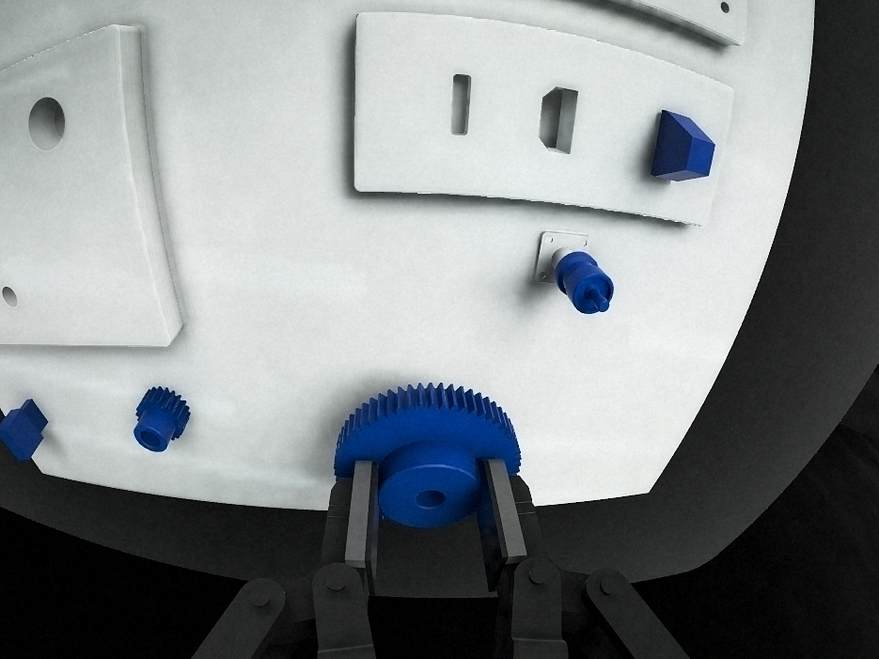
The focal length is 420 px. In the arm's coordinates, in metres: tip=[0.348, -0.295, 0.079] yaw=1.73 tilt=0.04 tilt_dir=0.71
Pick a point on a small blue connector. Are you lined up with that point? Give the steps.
Small blue connector: pixel (585, 275)
Going straight down, the gripper lands at: (424, 437)
Error right in the picture: about 0.041 m
Error up in the picture: about 0.066 m
Picture right, in the arm's axes = (cos(yaw), sin(yaw)) = (cos(1.73), sin(1.73)) = (-0.159, 0.987)
Picture up, in the arm's axes = (-sin(yaw), cos(yaw)) = (-0.987, -0.159)
Move = error right * picture right + error up * picture up = 0.041 * (-0.159, 0.987) + 0.066 * (-0.987, -0.159) = (-0.072, 0.030) m
Target = tip + move = (0.348, -0.295) + (-0.072, 0.030) = (0.276, -0.265) m
Length of the move = sqrt((-0.072)^2 + 0.030^2) = 0.078 m
Lined up (within 0.02 m)? 0.078 >= 0.02, so no
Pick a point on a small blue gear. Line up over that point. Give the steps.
Small blue gear: pixel (170, 420)
Going straight down, the gripper lands at: (424, 437)
Error right in the picture: about -0.102 m
Error up in the picture: about -0.001 m
Picture right, in the arm's axes = (cos(yaw), sin(yaw)) = (cos(1.73), sin(1.73)) = (-0.159, 0.987)
Picture up, in the arm's axes = (-sin(yaw), cos(yaw)) = (-0.987, -0.159)
Move = error right * picture right + error up * picture up = -0.102 * (-0.159, 0.987) + (-0.001) * (-0.987, -0.159) = (0.017, -0.101) m
Target = tip + move = (0.348, -0.295) + (0.017, -0.101) = (0.365, -0.396) m
Length of the move = sqrt(0.017^2 + (-0.101)^2) = 0.102 m
Lined up to begin with (within 0.02 m)? 0.102 >= 0.02, so no
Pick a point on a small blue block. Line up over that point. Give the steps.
Small blue block: pixel (674, 156)
Going straight down, the gripper lands at: (424, 437)
Error right in the picture: about 0.067 m
Error up in the picture: about 0.102 m
Picture right, in the arm's axes = (cos(yaw), sin(yaw)) = (cos(1.73), sin(1.73)) = (-0.159, 0.987)
Picture up, in the arm's axes = (-sin(yaw), cos(yaw)) = (-0.987, -0.159)
Move = error right * picture right + error up * picture up = 0.067 * (-0.159, 0.987) + 0.102 * (-0.987, -0.159) = (-0.111, 0.050) m
Target = tip + move = (0.348, -0.295) + (-0.111, 0.050) = (0.237, -0.245) m
Length of the move = sqrt((-0.111)^2 + 0.050^2) = 0.122 m
Lined up to begin with (within 0.02 m)? 0.122 >= 0.02, so no
